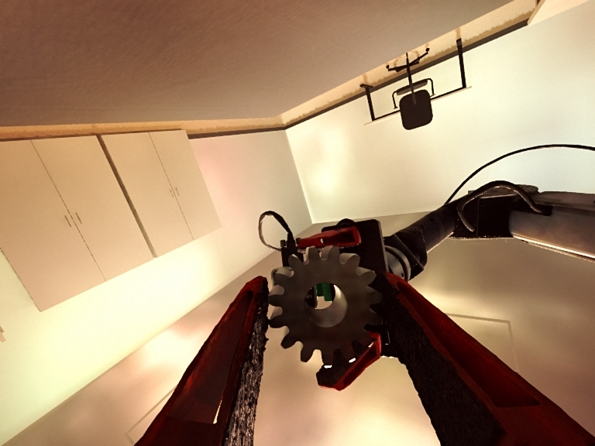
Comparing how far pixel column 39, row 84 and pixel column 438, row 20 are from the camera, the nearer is pixel column 39, row 84.
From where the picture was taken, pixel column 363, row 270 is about nine centimetres away.
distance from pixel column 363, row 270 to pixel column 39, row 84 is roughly fifty-two centimetres
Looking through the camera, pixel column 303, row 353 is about eight centimetres away.
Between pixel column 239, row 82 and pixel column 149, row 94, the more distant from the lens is pixel column 239, row 82.
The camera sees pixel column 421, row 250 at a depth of thirty-three centimetres.
